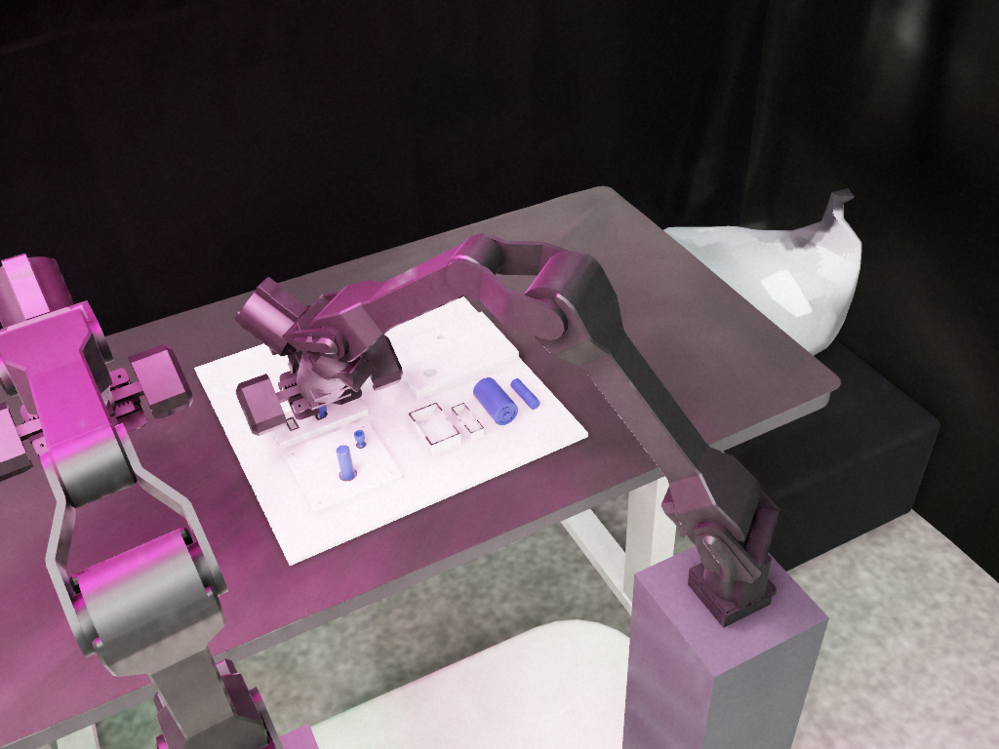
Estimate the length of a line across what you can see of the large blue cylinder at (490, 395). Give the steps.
Real span ≈ 6.6 cm
Edge pixels: (478, 381), (512, 420)
Span in pixels = sqrt((512 - 478)^2 + (420 - 381)^2) = 52 px
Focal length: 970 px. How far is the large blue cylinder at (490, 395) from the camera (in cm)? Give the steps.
Distance = focal length * real span / span in pixels = 970 * 6.6 / 52 = 123.1 cm
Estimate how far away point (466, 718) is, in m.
1.445
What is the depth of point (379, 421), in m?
1.205
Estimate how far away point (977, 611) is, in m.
1.895
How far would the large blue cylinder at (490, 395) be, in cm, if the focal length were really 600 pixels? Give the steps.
Distance = focal length * real span / span in pixels = 600 * 6.6 / 52 = 76.2 cm
